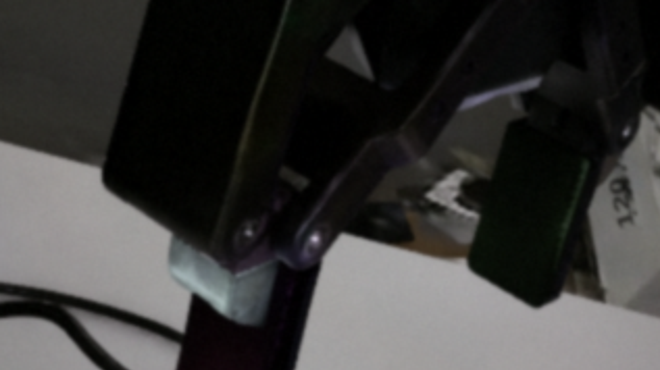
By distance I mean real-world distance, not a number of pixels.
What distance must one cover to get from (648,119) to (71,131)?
65.3cm

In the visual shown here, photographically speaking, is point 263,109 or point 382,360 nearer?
point 263,109

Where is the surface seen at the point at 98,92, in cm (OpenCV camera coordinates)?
(-25.7, -10.3, 177.5)

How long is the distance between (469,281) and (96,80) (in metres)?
0.819

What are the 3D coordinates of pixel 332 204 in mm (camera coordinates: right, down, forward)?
(0, 3, 266)

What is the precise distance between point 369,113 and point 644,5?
4.32 inches

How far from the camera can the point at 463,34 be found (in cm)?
26.8

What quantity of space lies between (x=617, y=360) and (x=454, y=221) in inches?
24.29

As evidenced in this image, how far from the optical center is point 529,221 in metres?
0.353

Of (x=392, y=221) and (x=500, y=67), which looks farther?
(x=392, y=221)

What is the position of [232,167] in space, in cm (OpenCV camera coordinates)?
(-1.5, -0.3, 24.1)

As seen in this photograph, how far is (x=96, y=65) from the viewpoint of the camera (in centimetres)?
176.1

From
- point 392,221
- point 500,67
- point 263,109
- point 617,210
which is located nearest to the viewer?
point 263,109

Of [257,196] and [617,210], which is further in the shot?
[617,210]

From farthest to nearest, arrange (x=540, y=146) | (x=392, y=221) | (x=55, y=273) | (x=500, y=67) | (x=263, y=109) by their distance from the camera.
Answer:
(x=392, y=221) → (x=55, y=273) → (x=540, y=146) → (x=500, y=67) → (x=263, y=109)

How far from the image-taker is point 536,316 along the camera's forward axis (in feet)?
3.355

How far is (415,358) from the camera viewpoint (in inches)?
36.22

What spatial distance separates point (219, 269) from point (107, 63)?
1523 millimetres

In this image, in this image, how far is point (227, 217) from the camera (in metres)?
0.245

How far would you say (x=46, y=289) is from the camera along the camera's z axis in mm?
866

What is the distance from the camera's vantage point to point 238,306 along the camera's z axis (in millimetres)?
269

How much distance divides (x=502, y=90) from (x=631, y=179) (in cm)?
147.8

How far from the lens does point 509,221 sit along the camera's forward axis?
357mm
